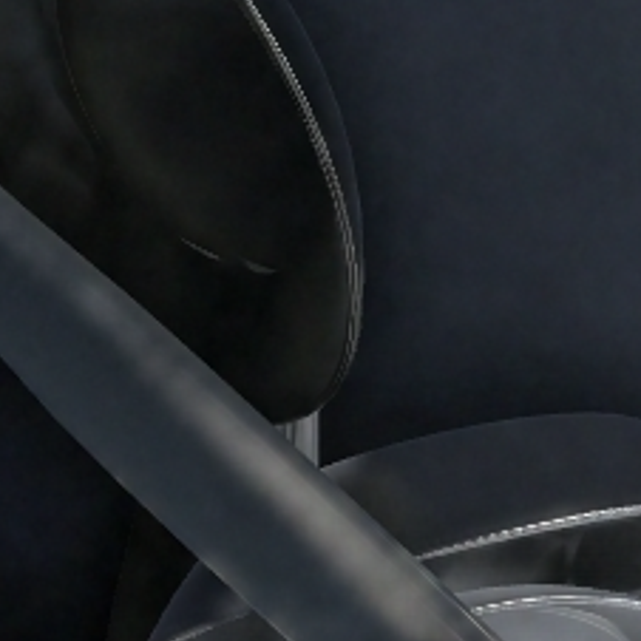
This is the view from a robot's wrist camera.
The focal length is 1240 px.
Give the 3D distance separating the point at (293,202) and the point at (32,475).

roughly 4.3 centimeters

Range to the point at (126,24)?

About 9.8 centimeters.

If I'm looking through this camera, how far away is the point at (358,514)?

8.2 centimeters.

how far behind the point at (293,202), depth-wise, is the point at (32,475)?

Approximately 2.3 centimeters.

Checking: how far is the point at (554,287) from my camera right now?

The point at (554,287) sits about 12.0 centimeters away.

